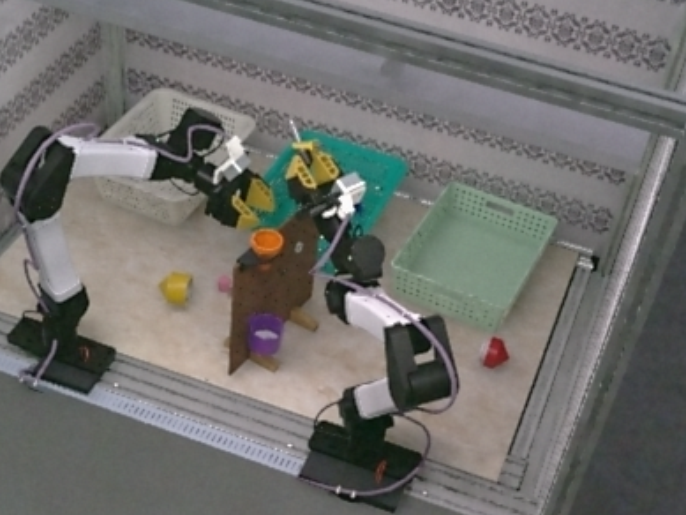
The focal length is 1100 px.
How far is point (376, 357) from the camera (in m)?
2.163
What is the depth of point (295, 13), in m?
1.069
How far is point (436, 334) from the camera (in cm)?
163.3
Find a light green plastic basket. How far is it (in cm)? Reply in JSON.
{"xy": [464, 261], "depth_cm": 237.5}
